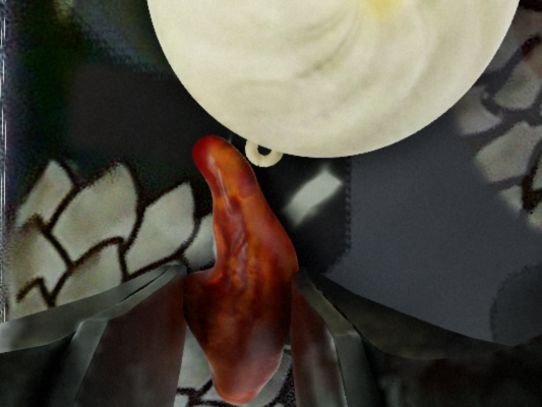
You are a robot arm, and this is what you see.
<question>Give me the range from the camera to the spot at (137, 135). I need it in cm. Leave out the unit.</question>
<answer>9.6</answer>
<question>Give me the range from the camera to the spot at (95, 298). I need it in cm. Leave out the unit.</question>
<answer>7.4</answer>
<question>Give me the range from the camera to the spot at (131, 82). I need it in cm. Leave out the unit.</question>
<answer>9.0</answer>
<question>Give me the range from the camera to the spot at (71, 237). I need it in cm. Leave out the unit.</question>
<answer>9.8</answer>
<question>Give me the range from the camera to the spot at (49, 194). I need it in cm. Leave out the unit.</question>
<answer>9.1</answer>
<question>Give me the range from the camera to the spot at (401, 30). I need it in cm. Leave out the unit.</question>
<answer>6.1</answer>
